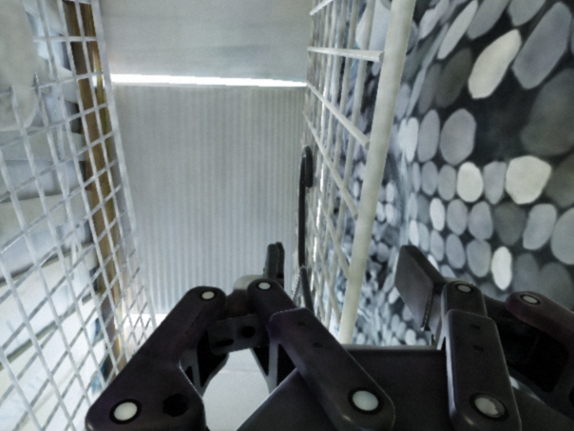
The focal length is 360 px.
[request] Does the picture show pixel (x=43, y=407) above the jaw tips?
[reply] No.
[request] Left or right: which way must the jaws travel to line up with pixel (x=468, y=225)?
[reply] Hmm, right.
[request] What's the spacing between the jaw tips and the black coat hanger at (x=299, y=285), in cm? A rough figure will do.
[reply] roughly 13cm
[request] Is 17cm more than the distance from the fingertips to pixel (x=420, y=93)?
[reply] no
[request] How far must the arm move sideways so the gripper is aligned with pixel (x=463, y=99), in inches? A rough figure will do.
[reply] For pixel (x=463, y=99): 5in to the right.
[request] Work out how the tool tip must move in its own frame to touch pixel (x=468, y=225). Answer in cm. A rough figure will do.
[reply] Move 13cm to the right, 3cm down and 13cm forward.
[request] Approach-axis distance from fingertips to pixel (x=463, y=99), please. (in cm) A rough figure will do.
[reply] Still 16cm.
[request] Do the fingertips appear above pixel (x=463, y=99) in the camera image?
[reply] No.
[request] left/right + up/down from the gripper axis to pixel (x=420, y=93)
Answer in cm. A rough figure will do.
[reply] The alignment correction needed for pixel (x=420, y=93) in the tool frame is 12cm to the right and 7cm up.
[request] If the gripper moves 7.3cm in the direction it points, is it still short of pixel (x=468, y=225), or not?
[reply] yes
